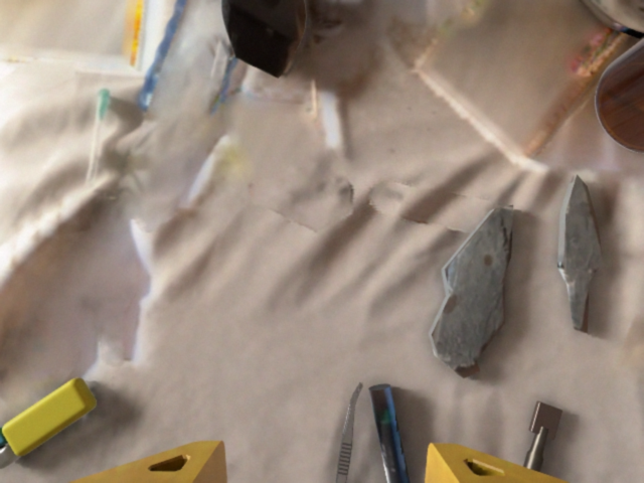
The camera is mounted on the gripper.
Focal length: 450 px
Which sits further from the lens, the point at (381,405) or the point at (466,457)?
point at (381,405)
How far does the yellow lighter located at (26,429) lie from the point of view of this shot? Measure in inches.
9.9
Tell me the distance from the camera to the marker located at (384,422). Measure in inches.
10.0
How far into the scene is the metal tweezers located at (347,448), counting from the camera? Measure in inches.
10.2
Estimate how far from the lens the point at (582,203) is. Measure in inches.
10.8
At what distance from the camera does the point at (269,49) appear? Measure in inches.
10.5
